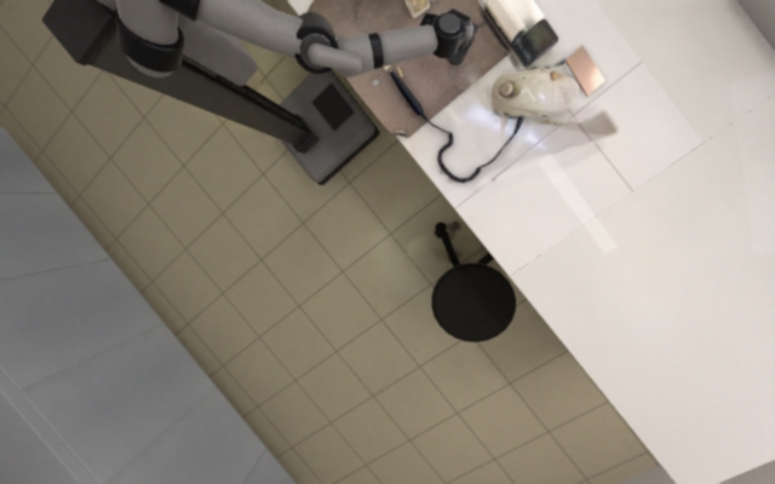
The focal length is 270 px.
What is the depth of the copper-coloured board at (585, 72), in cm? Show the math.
Physical size ≈ 11.7 cm
Edge pixels: (573, 53), (595, 88)
Size in the image = sqrt((595 - 573)^2 + (88 - 53)^2) = 41 px
Depth = focal length * physical size / size in the image = 270 * 11.7 / 41 = 77.0 cm
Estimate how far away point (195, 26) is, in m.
0.615
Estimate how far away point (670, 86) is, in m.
0.759
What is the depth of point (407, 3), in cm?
80.6
